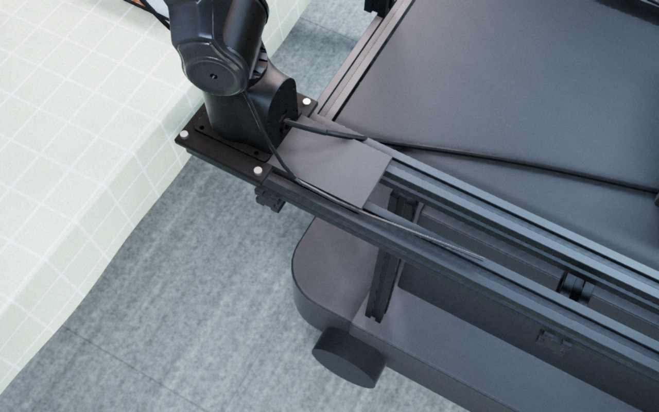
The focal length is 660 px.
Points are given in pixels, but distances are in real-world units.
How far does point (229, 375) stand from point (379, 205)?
18.12 inches

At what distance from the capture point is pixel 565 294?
0.682 m

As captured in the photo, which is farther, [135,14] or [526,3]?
[526,3]

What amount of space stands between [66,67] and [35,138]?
0.325ft

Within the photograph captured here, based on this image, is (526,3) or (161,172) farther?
(526,3)

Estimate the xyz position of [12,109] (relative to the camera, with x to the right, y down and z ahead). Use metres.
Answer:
(-0.348, -0.106, 0.724)

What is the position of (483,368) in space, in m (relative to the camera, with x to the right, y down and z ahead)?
(0.258, 0.273, 1.103)

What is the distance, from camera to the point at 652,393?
1.004 metres

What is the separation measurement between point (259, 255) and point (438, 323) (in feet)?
1.586

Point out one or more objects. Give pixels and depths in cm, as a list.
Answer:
- wires [342,135]: 71.0 cm

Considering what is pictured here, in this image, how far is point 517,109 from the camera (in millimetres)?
787

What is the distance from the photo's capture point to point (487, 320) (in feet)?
3.580

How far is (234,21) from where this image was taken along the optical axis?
59.8 cm

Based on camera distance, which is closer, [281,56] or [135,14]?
[135,14]

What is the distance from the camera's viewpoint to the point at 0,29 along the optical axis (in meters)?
0.779

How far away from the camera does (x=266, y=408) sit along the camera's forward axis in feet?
4.291

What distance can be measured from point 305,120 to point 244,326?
2.483ft

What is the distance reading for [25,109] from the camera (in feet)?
2.377
